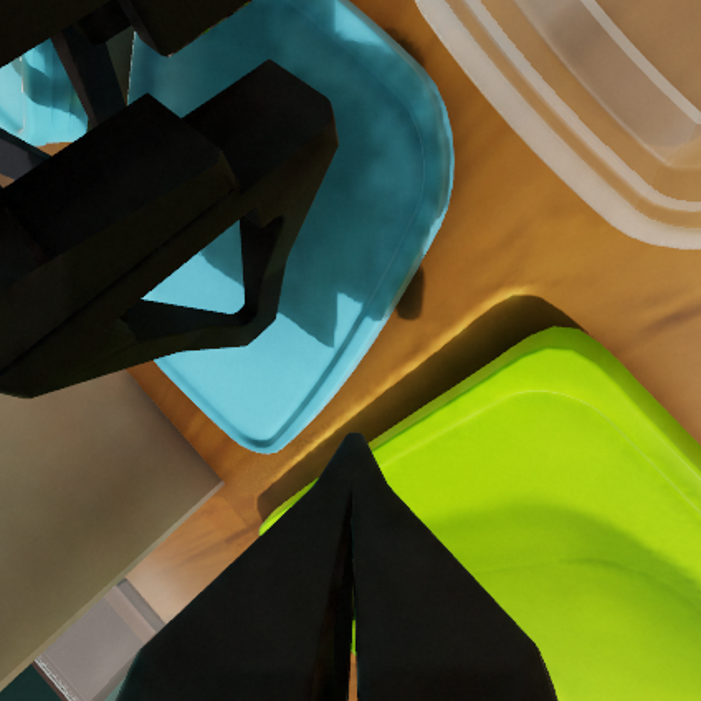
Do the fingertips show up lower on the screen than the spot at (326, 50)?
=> yes
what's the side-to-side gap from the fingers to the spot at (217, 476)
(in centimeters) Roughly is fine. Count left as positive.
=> 9
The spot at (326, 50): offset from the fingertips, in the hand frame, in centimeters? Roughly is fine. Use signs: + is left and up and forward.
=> (1, 10, 3)
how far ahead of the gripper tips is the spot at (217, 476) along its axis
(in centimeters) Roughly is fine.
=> 10
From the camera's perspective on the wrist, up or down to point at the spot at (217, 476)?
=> down
